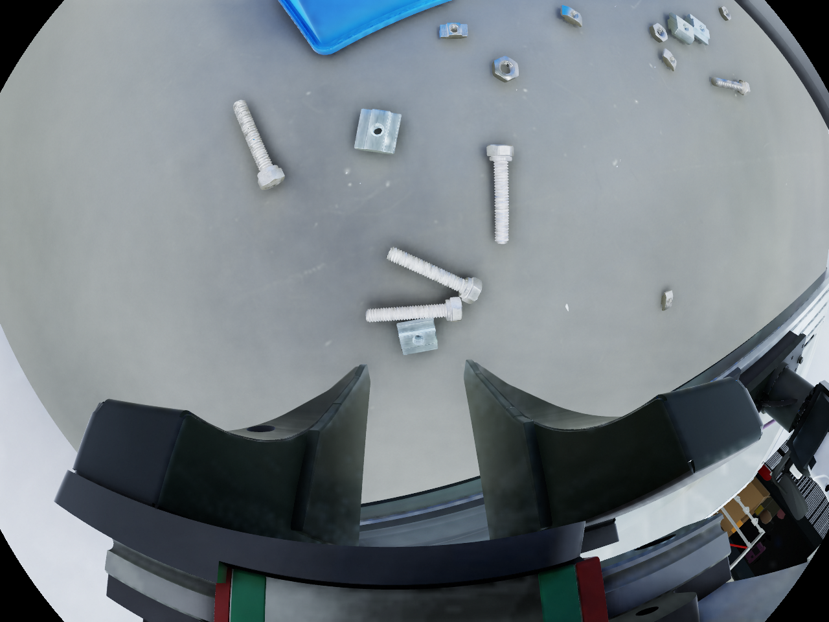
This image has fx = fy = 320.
- Is the silver screw located at (454, 304) on the left or right of the gripper as seen in the photo?
- Right.
- Is the pointing axis of your fingers within 5 centimeters of the square nut located at (368, 128)?
- No.
- Tell me the distance from the camera to the silver screw located at (454, 304). Use cm.
- Approx. 16.3 centimeters.
